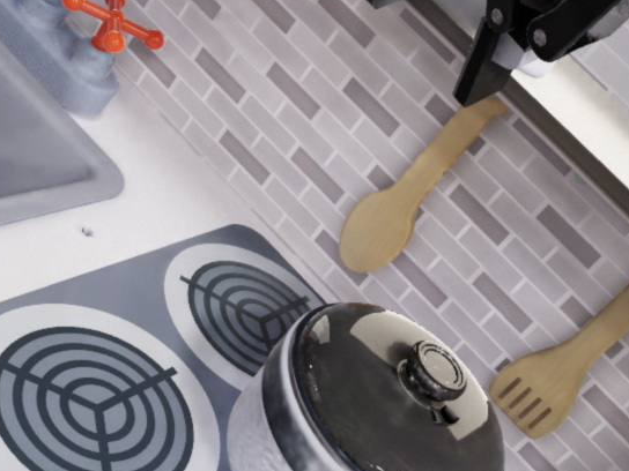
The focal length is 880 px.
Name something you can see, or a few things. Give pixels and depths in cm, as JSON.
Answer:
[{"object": "red faucet handle", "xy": [116, 21], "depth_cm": 51.5}, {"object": "wooden utensil", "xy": [537, 409], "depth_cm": 49.9}, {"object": "dark pot lid", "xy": [392, 421], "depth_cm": 36.5}]

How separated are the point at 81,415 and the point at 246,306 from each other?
13.7cm

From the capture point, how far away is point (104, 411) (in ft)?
1.276

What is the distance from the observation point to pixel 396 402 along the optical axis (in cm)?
37.5

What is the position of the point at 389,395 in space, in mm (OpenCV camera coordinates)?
(32, 69, 376)

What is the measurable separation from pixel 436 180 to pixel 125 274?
0.582 feet

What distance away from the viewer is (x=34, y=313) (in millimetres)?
407

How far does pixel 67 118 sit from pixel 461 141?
8.92 inches

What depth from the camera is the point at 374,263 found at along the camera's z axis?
0.533 metres

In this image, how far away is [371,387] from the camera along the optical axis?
0.374 m

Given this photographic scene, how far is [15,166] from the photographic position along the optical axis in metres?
0.532

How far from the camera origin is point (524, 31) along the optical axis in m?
0.271

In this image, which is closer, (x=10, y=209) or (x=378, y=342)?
(x=378, y=342)

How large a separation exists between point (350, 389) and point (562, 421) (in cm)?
18.6

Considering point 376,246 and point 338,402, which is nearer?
point 338,402

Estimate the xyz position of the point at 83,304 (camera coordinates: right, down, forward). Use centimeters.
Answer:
(-10.7, 3.3, 42.9)

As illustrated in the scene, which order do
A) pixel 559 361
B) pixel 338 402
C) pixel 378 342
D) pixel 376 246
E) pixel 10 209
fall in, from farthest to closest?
1. pixel 376 246
2. pixel 559 361
3. pixel 10 209
4. pixel 378 342
5. pixel 338 402

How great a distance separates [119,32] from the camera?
1.652ft
